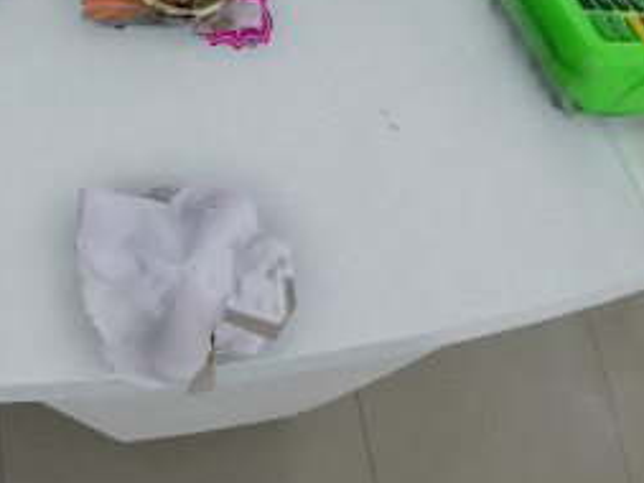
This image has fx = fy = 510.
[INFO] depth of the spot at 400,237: 4.8 in
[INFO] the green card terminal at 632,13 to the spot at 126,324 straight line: 7.5 in
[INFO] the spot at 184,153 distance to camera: 4.6 in
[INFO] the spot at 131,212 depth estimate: 3.6 in
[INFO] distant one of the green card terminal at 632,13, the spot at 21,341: The green card terminal at 632,13
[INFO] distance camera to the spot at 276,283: 3.6 in
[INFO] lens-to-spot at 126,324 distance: 3.2 in
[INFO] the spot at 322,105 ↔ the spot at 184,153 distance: 1.6 in
